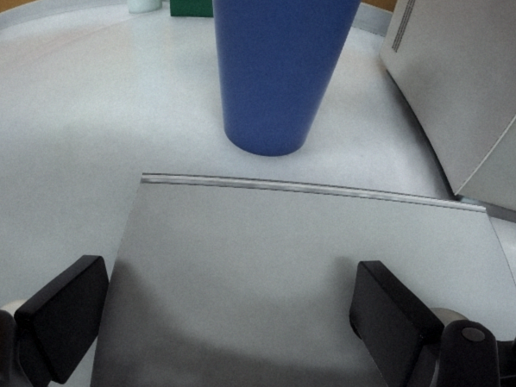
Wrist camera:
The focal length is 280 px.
The drip tray near (x=194, y=180) lies to the gripper's left.
Relative to the gripper's fingertips, the point at (x=92, y=33) is positioned 23.5 centimeters left, 22.4 centimeters up and 30.4 centimeters forward.
The gripper's remaining advance to be level with the point at (x=47, y=202) is 5.4 centimeters.
For the fingertips to be even with the drip tray near (x=194, y=180), the arm must advance 2.3 centimeters.
